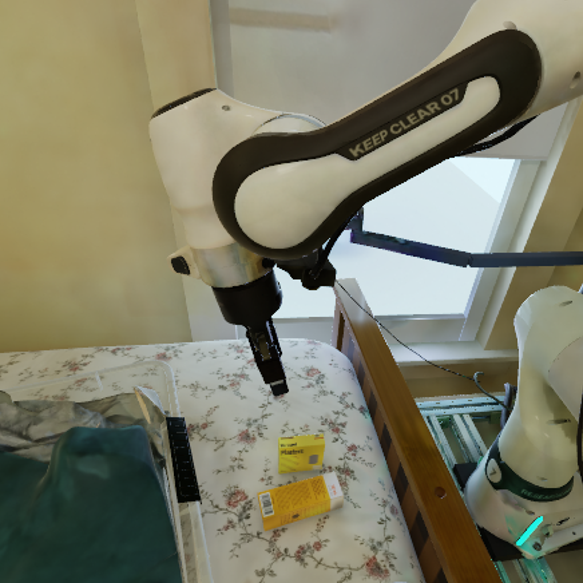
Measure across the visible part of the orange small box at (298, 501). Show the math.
Actual size ≈ 13.6 cm
Endpoints: (261, 512), (340, 489)
Size in the image = √((340 - 261)² + (512 - 489)²) = 82 px
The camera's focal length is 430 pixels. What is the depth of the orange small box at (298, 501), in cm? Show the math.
Depth = focal length · actual size / size in the image = 430 · 13.6 / 82 = 71.3 cm
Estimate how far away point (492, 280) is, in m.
1.427
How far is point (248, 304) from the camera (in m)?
0.475
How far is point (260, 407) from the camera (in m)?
0.890
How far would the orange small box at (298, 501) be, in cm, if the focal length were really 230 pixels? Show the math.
Depth = focal length · actual size / size in the image = 230 · 13.6 / 82 = 38.1 cm
